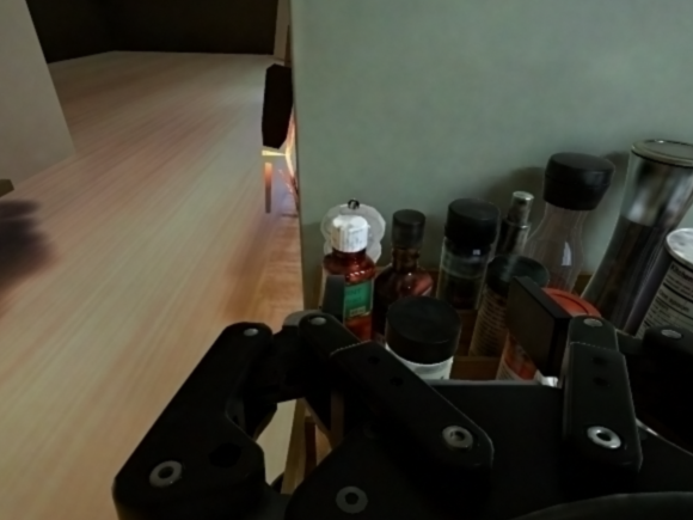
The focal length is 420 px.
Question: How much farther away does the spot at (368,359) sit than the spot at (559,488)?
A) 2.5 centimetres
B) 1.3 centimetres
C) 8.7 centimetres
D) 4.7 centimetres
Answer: A

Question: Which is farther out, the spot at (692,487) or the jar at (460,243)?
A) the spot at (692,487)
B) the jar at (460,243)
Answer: B

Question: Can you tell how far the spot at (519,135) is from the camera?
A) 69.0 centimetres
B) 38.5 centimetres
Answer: B

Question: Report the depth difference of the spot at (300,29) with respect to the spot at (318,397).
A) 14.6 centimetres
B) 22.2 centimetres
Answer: B

